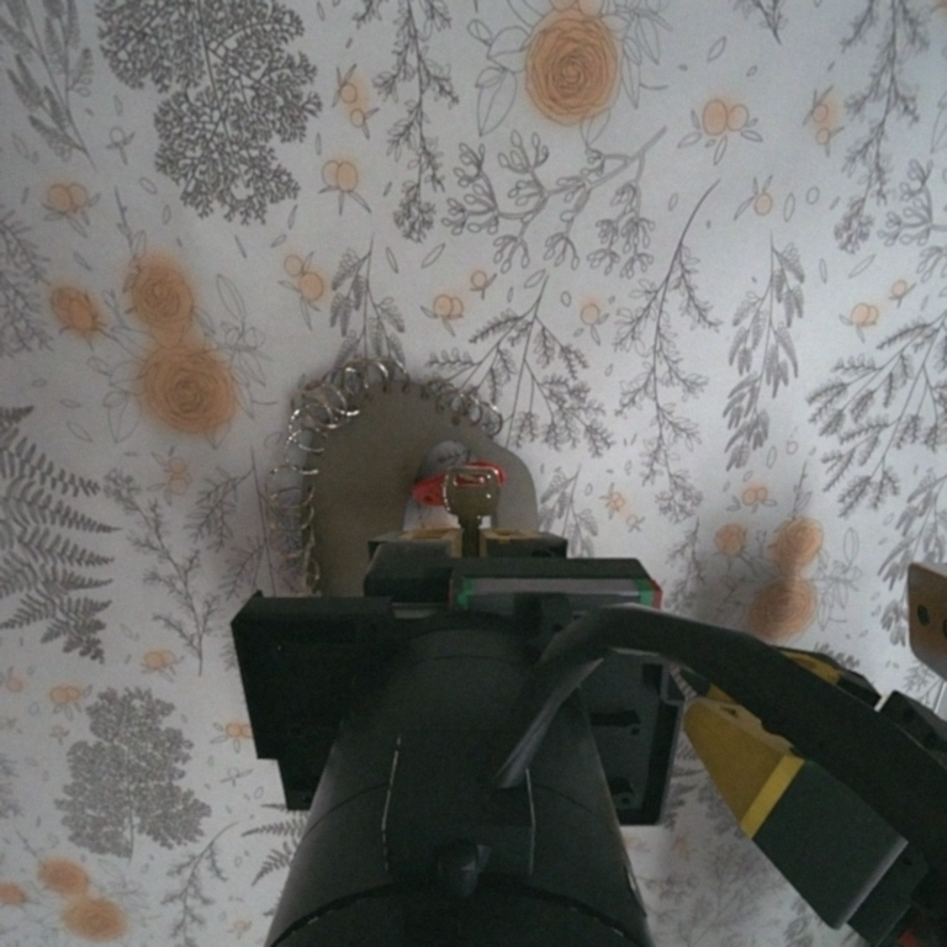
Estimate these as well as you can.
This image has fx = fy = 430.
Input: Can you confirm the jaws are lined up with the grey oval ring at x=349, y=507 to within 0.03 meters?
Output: no
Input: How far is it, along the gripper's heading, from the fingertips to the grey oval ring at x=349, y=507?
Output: 0.025 meters
